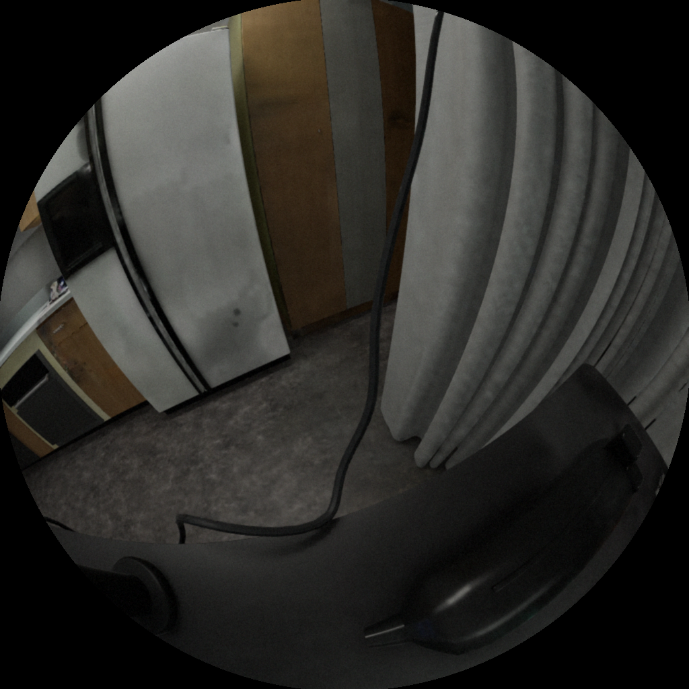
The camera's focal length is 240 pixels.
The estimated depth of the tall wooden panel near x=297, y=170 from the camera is 85cm.
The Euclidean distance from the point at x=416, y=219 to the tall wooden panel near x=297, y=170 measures 71cm.
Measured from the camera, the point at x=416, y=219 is 48cm away.
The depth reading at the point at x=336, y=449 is 96cm.
